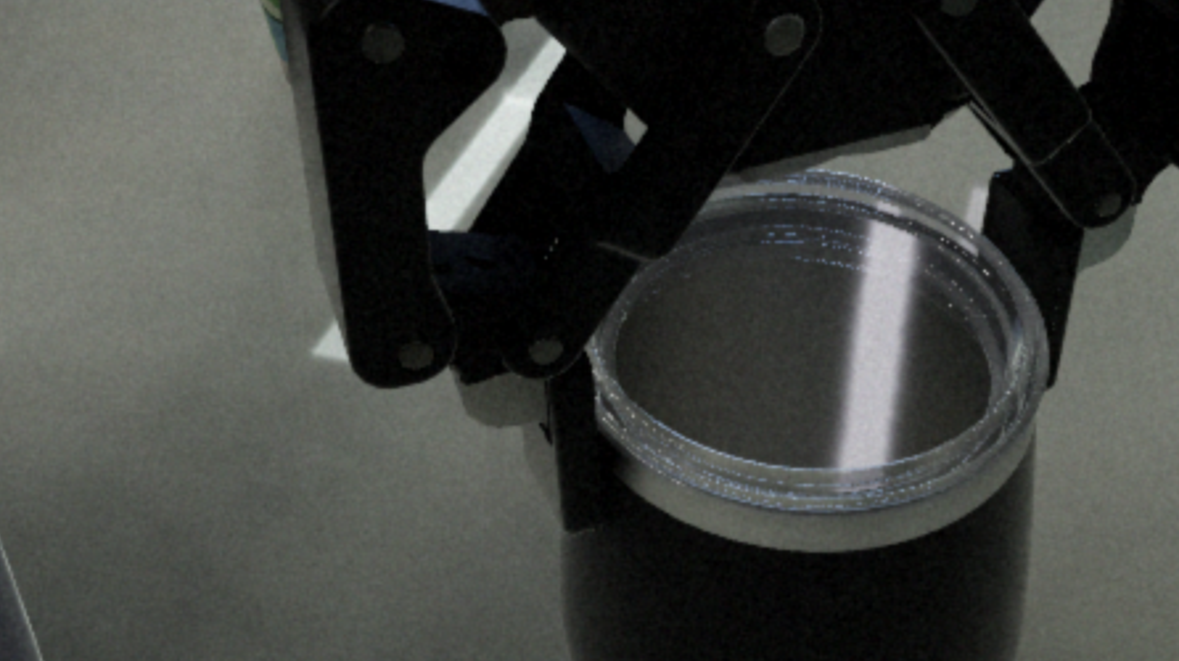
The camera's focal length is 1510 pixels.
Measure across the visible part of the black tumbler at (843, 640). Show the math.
True span ≈ 8.1 cm
Edges: (566, 647), (1022, 636)
Span in the image = √((1022 - 566)² + (647 - 636)²) = 456 px
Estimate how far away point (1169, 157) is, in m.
0.244
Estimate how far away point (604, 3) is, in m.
0.186
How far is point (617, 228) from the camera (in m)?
0.199
